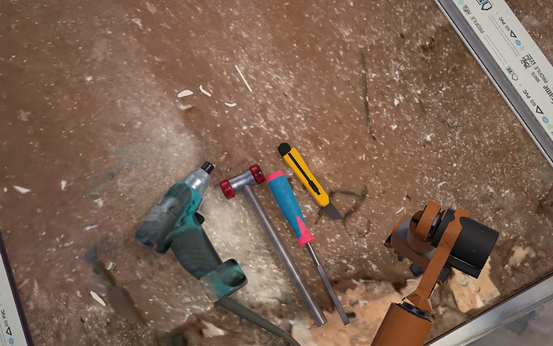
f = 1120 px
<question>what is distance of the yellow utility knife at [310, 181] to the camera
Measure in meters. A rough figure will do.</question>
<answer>Roughly 1.8 meters from the viewpoint.</answer>
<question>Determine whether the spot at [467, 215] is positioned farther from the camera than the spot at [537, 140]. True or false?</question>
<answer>False.</answer>
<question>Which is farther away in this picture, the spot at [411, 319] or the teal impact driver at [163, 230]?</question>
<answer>The teal impact driver at [163, 230] lies farther out.</answer>
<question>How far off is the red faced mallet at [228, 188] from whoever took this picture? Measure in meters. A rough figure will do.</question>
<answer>I'd say 1.8 meters.</answer>
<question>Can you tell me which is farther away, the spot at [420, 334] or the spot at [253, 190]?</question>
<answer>the spot at [253, 190]</answer>
